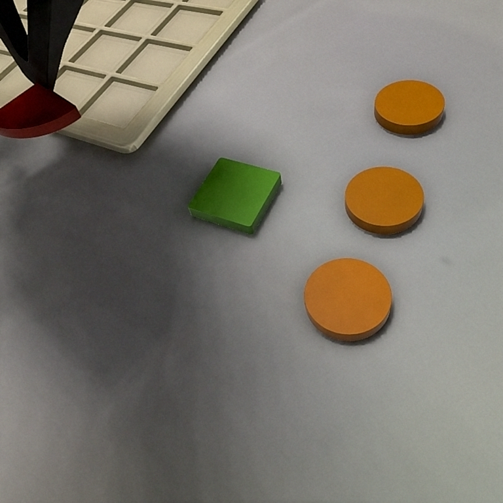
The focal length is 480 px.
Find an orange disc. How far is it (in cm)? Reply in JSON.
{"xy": [397, 190], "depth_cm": 16.0}
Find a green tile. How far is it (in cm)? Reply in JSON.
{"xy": [245, 194], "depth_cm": 16.9}
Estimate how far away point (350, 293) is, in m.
0.142
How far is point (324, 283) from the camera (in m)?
0.145
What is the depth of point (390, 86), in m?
0.188
